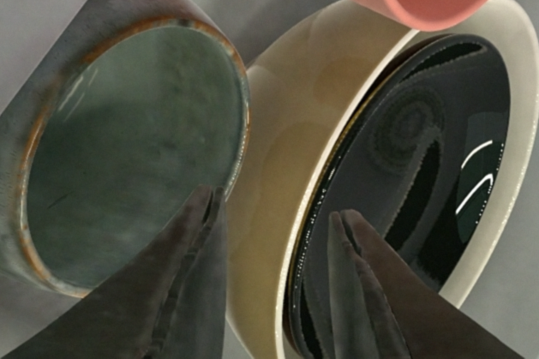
* **the spot at pixel x=6, y=65 approach-axis distance ahead of gripper (metres):** 0.01
* **end effector tip to the spot at pixel x=10, y=42 distance (metres):** 0.05
